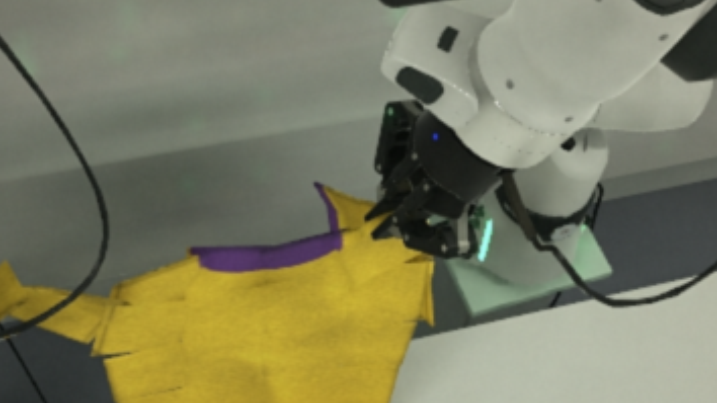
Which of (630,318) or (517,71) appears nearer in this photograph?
(517,71)

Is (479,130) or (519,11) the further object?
(479,130)

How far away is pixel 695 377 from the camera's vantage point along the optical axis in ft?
4.086

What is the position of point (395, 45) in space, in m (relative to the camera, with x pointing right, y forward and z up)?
(0.024, 0.692, 0.098)

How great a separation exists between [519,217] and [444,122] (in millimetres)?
82

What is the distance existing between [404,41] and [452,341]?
614 mm

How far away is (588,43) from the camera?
60.7 cm

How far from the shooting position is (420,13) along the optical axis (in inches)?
27.96

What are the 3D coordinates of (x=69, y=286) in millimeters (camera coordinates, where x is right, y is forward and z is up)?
(-528, 1982, -156)

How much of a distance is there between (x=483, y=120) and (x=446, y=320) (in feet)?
3.208

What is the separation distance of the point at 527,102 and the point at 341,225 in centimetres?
42.5

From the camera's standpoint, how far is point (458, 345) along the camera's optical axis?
1240 millimetres

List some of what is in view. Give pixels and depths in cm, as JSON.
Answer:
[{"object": "shirt", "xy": [308, 397], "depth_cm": 108.0}]

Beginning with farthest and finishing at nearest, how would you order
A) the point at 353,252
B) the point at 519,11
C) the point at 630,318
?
the point at 630,318
the point at 353,252
the point at 519,11

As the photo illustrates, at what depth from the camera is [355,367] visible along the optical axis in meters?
1.051

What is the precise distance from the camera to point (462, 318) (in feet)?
5.115

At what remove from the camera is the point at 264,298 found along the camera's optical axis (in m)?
0.937

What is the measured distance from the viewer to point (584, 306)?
1285 mm
